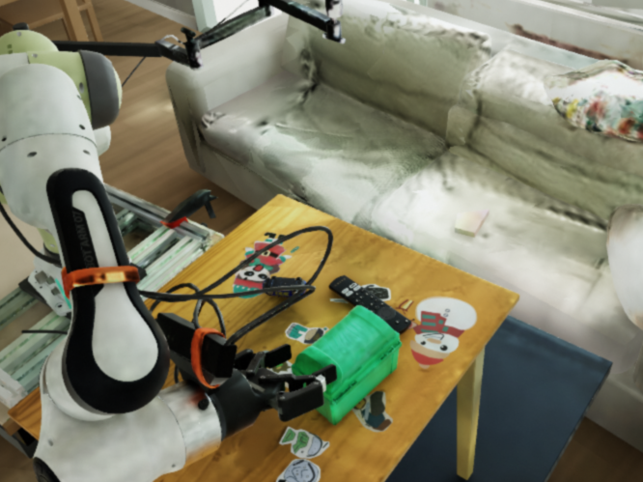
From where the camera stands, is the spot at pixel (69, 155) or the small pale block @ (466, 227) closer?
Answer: The spot at pixel (69, 155).
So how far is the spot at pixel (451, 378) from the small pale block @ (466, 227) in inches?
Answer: 42.1 in.
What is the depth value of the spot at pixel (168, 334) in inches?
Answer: 31.8 in.
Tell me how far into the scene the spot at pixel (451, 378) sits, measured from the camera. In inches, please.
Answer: 38.5 in.
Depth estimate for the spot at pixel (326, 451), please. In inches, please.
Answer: 35.8 in.
